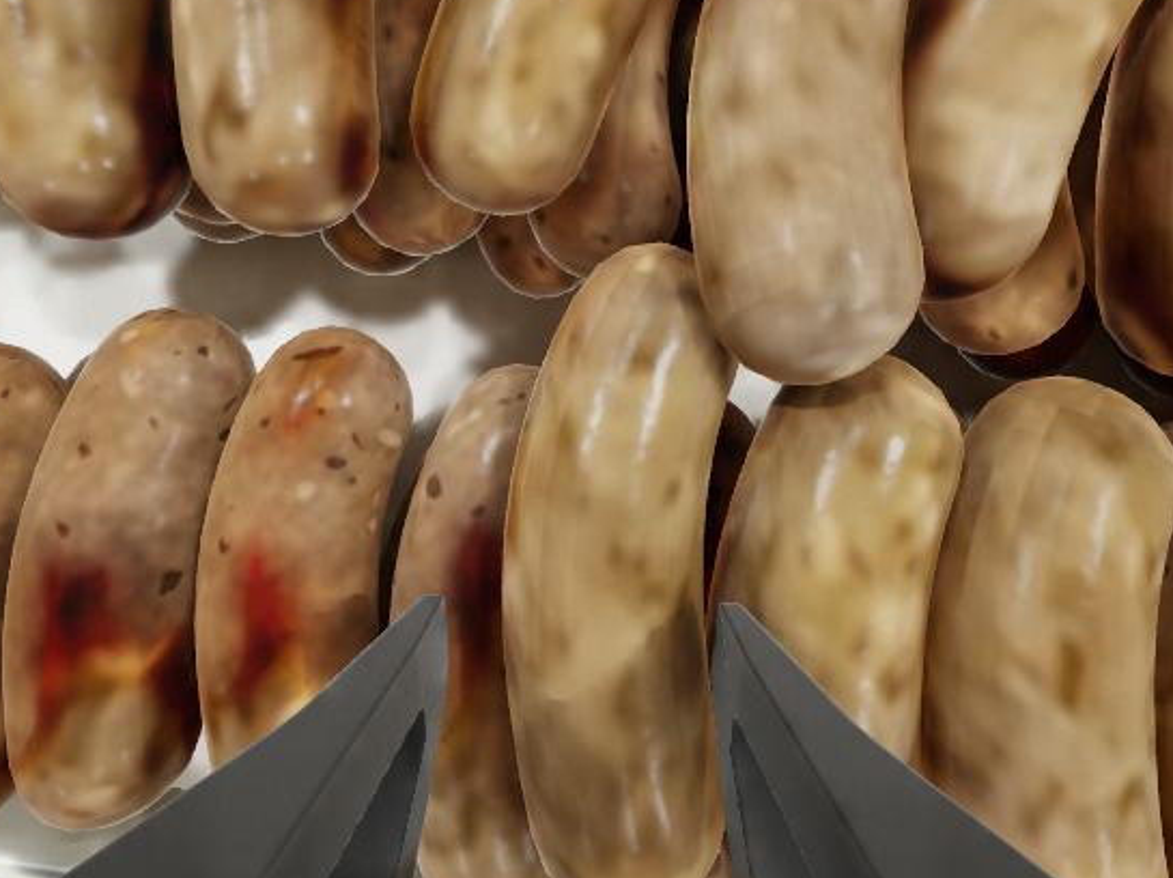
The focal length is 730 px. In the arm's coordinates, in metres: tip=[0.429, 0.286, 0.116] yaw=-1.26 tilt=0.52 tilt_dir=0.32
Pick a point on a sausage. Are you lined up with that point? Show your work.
Sausage: pixel (638, 457)
Where the gripper would land: (582, 591)
Error right in the image ≈ 0.007 m
Error up in the image ≈ 0.025 m
Image right, in the arm's axes = (cos(yaw), sin(yaw)) = (cos(-1.26), sin(-1.26)) = (0.306, -0.952)
Image up, in the arm's axes = (-sin(yaw), cos(yaw)) = (0.952, 0.306)
Move = error right · image right + error up · image up = 0.007 · (0.306, -0.952) + 0.025 · (0.952, 0.306) = (0.026, 0.001) m
Goal = tip + move = (0.429, 0.286) + (0.026, 0.001) = (0.455, 0.287) m
Distance to move = √(0.026² + 0.001²) = 0.026 m
Lined up (within 0.02 m)? 0.026 ≥ 0.02, so no
